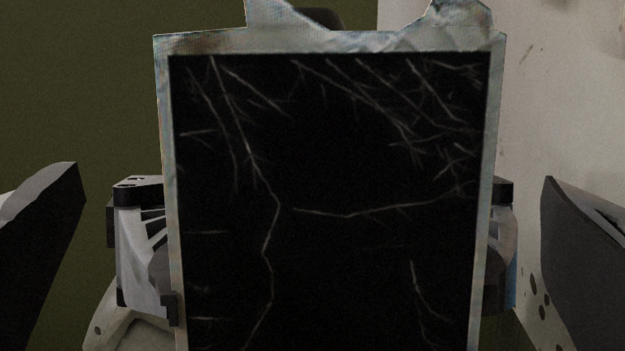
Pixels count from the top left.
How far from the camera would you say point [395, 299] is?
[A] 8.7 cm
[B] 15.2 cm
B
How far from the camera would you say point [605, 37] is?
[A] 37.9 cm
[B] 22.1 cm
A
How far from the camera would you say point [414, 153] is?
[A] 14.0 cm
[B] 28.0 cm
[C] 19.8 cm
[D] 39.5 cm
A
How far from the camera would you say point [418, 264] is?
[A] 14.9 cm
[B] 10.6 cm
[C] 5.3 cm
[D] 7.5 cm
A
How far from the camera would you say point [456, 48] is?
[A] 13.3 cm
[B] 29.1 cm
A
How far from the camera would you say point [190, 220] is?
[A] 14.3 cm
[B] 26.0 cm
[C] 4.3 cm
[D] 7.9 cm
A
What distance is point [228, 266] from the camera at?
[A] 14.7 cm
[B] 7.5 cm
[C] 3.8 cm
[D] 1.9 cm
A
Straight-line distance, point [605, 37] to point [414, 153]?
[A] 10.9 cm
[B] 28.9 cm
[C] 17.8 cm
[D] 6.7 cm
B
